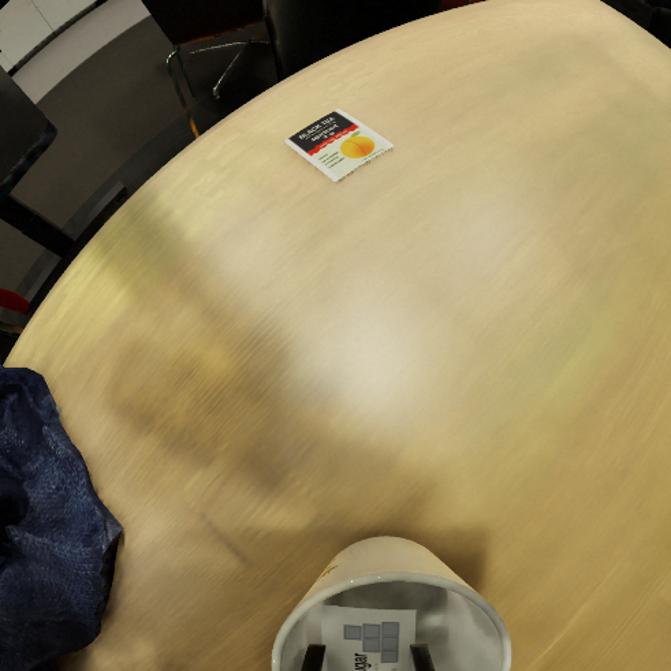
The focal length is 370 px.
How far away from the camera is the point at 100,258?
0.26 m

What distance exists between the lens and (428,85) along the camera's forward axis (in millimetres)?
278

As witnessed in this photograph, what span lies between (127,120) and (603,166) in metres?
1.88

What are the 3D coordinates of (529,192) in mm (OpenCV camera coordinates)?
(141, -114, 240)

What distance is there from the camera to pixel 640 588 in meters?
0.15

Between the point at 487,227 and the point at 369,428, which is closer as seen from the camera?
the point at 369,428

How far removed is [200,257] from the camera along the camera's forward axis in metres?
0.25

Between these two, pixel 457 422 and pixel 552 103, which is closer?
pixel 457 422

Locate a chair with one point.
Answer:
(234,7)

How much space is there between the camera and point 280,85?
29.2 centimetres

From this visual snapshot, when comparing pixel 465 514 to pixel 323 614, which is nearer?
pixel 323 614

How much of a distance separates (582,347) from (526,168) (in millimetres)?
146

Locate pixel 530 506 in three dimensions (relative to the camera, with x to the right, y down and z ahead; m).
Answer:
(0.118, 0.099, 0.183)

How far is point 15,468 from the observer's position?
8.61 inches

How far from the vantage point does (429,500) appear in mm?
191

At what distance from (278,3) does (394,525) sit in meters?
0.53

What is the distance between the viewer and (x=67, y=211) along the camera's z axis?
126.3 cm

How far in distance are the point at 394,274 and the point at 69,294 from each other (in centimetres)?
25.9
